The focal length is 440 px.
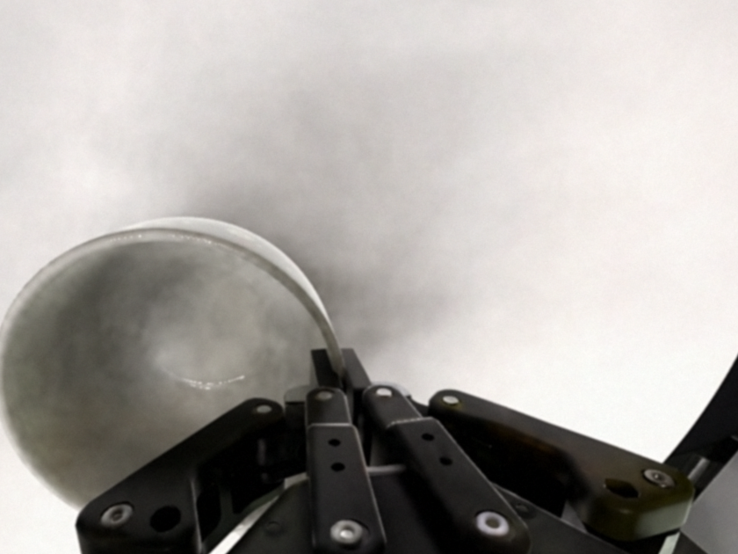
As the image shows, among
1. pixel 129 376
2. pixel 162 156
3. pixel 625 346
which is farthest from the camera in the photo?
pixel 625 346

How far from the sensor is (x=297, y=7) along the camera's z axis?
0.745 ft

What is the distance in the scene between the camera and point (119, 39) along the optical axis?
20.8 cm

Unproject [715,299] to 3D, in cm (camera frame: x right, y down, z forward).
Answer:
(22.5, 2.0, 33.5)

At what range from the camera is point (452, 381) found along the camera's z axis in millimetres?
302

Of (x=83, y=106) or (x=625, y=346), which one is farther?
(x=625, y=346)

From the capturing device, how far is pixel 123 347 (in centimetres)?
19.9

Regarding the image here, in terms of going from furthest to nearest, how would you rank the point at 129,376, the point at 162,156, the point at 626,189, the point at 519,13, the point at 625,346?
1. the point at 625,346
2. the point at 626,189
3. the point at 519,13
4. the point at 162,156
5. the point at 129,376

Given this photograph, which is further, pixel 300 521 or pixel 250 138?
pixel 250 138

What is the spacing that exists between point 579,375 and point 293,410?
26.1 centimetres

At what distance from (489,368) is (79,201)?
269 mm

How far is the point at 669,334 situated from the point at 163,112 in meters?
0.348

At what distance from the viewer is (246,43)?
0.224 meters

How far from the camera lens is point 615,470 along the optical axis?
0.331 feet

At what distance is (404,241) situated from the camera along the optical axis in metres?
0.269

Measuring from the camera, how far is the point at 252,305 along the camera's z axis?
0.708 ft

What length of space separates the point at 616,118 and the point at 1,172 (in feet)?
1.086

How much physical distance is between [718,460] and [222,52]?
1809mm

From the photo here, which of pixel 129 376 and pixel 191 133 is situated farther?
pixel 191 133

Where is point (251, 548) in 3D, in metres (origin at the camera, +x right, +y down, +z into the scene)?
(-0.022, 0.050, 0.072)

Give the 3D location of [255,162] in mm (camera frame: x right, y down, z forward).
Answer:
(-63, -59, 237)

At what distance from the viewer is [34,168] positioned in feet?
0.685
